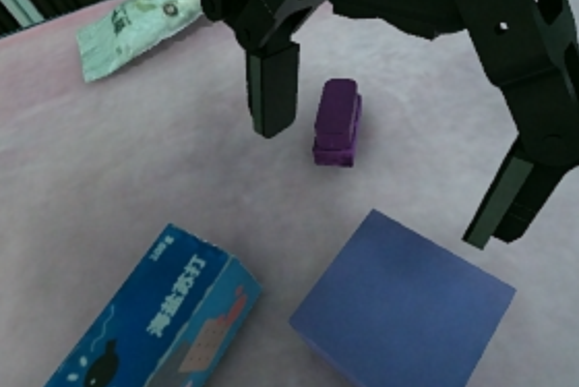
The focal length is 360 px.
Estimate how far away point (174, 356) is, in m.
0.182
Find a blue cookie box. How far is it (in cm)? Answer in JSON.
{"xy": [129, 344], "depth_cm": 18.2}
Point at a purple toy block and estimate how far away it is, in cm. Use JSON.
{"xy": [327, 141], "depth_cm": 26.6}
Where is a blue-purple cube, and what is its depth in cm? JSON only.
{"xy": [389, 299], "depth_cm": 15.7}
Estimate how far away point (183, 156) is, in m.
0.320
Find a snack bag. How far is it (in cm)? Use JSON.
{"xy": [145, 11], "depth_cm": 39.6}
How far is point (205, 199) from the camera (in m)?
0.290
